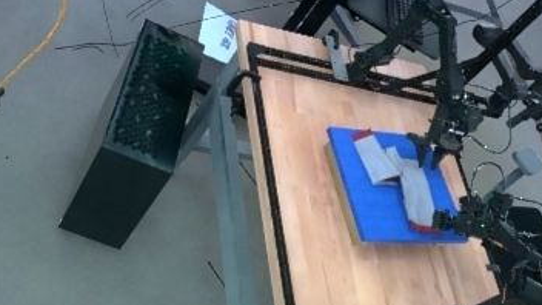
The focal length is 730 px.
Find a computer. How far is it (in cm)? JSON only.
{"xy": [140, 145], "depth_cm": 223.3}
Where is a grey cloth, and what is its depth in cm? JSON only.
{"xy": [421, 204], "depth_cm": 207.7}
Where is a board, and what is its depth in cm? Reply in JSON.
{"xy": [368, 205], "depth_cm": 199.1}
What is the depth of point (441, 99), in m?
2.103
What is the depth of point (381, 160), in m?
2.064
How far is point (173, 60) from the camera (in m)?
2.499
